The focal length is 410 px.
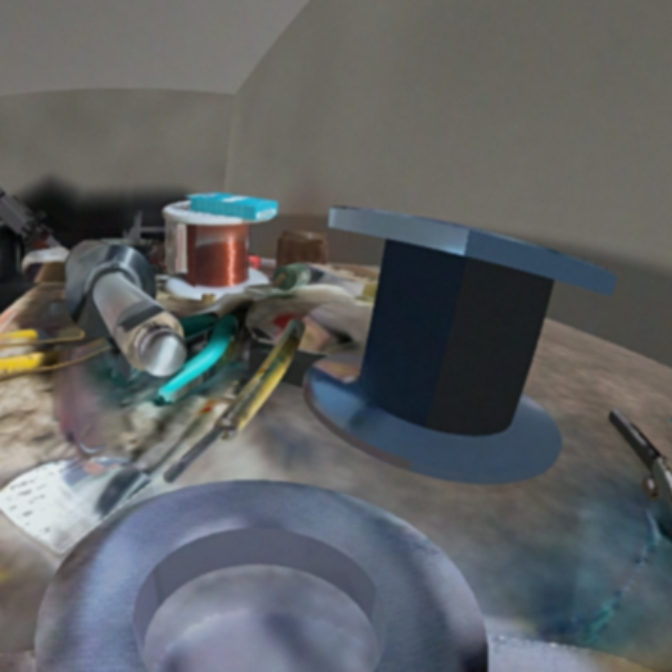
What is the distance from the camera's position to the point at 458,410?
15.7cm

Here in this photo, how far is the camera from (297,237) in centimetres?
66.1

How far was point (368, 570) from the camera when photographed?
0.267 ft

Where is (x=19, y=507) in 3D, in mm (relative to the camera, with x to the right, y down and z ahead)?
(-100, 52, 93)

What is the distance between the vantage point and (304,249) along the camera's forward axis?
0.661 meters

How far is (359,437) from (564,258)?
0.095m

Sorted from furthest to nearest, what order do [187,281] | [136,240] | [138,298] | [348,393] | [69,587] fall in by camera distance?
1. [136,240]
2. [187,281]
3. [348,393]
4. [138,298]
5. [69,587]

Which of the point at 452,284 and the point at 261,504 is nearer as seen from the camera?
the point at 261,504

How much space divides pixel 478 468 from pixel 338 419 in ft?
0.188

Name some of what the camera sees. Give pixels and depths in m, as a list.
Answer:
- blue spool (405,382): 0.163 m
- white paper label (54,494): 0.104 m
- thick grey ring (211,532): 0.088 m
- grey cylinder (155,338): 0.128 m

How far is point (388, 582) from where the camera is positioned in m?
0.078

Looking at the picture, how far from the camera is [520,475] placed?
0.139m

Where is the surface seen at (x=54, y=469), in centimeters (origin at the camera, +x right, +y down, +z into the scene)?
(-10.0, 4.6, 11.6)

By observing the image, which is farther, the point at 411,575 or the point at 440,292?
the point at 440,292

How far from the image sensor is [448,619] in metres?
0.068

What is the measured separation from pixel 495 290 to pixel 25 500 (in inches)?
7.06

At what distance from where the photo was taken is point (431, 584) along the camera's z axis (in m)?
0.078

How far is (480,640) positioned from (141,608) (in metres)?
0.071
